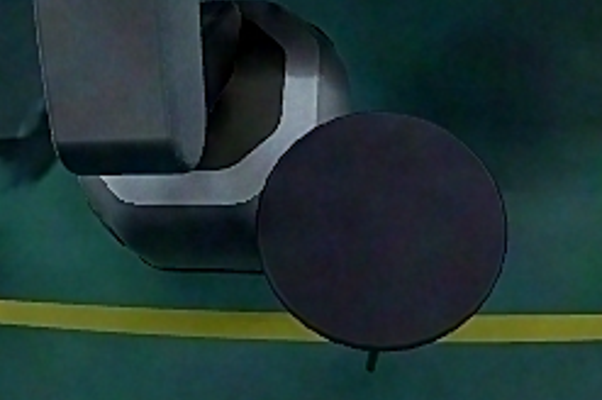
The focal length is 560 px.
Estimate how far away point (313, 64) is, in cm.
95.7
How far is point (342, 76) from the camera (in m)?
1.027
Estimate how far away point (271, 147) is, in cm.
90.8
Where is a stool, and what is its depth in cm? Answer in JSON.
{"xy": [405, 206], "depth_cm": 69.3}
